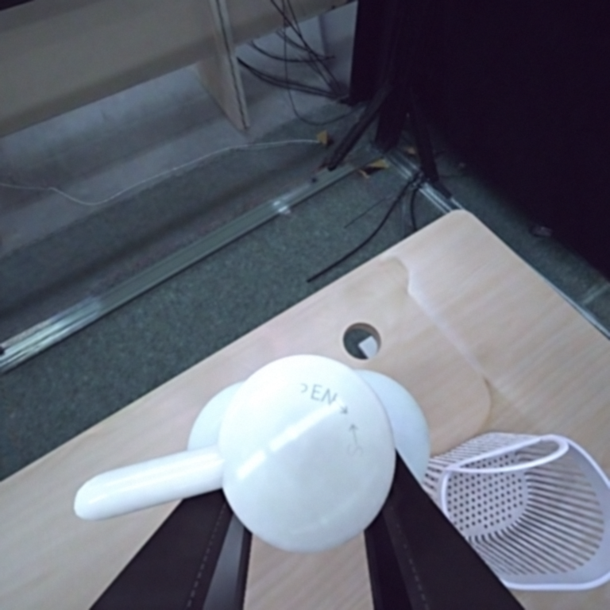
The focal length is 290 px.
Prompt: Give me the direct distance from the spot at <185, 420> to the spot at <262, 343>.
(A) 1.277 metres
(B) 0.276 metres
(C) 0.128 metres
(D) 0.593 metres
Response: C

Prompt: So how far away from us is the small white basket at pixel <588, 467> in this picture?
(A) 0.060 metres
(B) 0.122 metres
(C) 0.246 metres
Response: C

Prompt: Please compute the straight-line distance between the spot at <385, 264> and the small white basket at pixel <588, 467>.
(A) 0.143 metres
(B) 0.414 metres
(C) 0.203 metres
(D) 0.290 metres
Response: D

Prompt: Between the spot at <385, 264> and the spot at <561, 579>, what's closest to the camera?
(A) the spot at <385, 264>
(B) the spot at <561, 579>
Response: B

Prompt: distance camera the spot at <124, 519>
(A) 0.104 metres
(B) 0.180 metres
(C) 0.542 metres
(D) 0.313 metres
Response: D

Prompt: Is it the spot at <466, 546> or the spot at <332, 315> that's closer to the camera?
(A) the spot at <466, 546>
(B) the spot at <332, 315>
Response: A

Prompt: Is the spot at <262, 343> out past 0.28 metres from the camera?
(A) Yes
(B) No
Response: A

